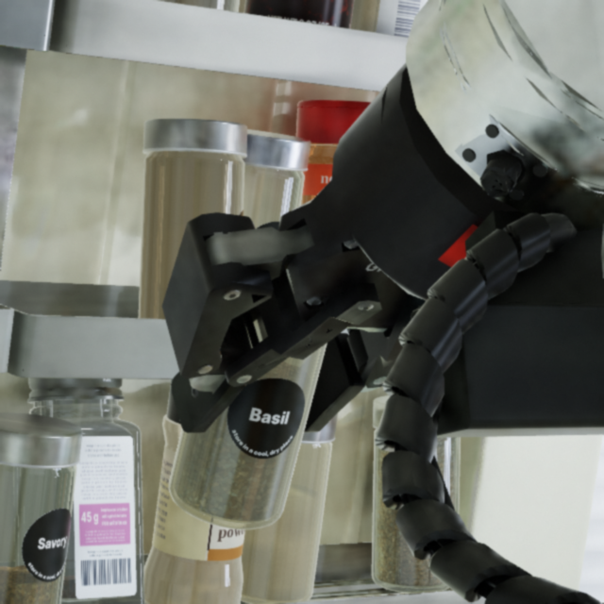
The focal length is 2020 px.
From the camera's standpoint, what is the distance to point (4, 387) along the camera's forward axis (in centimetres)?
88.2

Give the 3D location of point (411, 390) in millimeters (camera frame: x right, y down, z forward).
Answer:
(27, 22, 501)

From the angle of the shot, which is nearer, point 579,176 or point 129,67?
point 579,176

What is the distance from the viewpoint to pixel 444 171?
0.587 meters

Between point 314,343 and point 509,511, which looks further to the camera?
point 509,511

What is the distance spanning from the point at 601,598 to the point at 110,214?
52.2 centimetres

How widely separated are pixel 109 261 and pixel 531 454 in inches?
10.92

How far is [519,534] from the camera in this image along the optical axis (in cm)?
106.5

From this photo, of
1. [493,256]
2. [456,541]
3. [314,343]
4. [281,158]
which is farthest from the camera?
[281,158]

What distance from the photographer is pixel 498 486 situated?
104.9 centimetres

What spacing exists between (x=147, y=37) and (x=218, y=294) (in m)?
0.206

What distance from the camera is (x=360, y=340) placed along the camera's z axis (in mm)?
708

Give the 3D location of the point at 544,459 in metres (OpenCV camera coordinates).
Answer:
(0.128, 0.083, 1.066)

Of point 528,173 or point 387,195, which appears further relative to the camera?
point 387,195

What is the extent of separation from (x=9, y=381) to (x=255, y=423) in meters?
0.213

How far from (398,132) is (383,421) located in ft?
0.408

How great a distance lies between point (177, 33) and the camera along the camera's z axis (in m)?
0.802

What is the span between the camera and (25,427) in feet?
2.670

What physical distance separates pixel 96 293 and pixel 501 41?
38.7 centimetres

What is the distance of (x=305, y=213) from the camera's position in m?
0.628

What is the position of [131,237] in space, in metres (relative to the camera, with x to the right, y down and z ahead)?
(-0.077, -0.029, 0.909)

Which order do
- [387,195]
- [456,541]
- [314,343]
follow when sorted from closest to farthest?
[456,541]
[387,195]
[314,343]

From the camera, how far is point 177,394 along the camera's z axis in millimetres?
711
